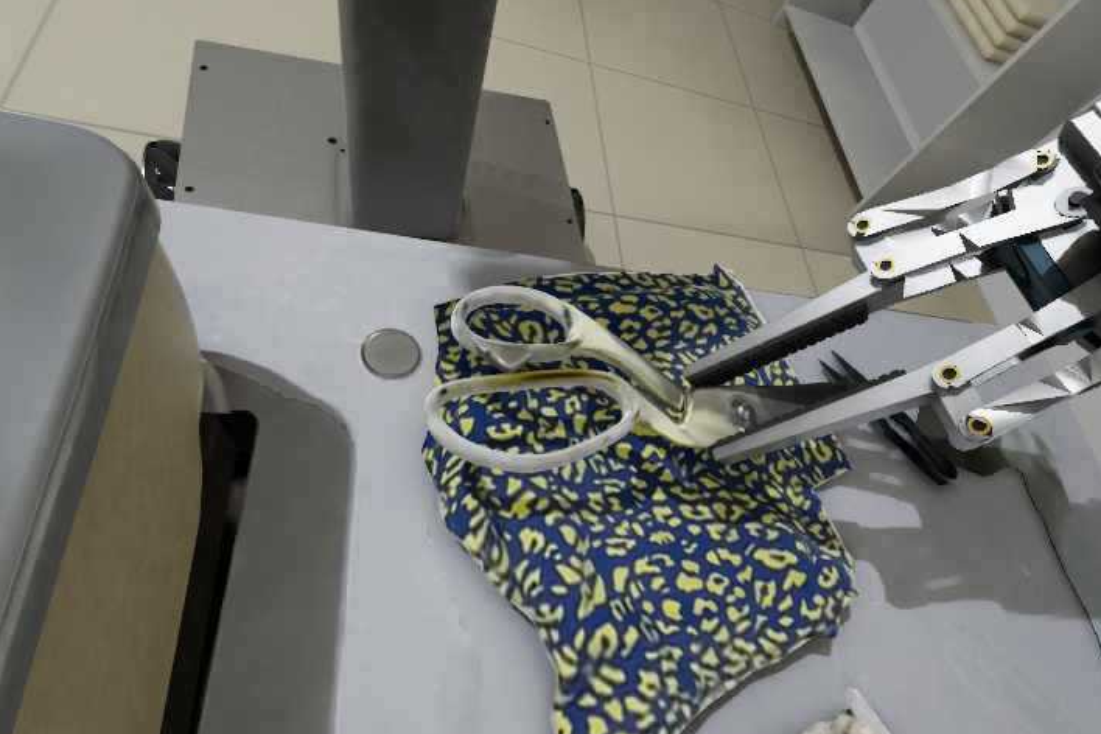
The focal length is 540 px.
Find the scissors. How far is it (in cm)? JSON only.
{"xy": [725, 419], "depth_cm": 22.2}
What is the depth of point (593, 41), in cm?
172.5
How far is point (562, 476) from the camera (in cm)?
22.3
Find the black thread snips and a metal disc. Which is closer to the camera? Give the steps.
Black thread snips: at (938, 456), depth: about 32.6 cm
Metal disc: at (395, 361), depth: about 24.0 cm
Depths: 24.0 < 32.6
Answer: metal disc
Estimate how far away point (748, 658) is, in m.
0.223
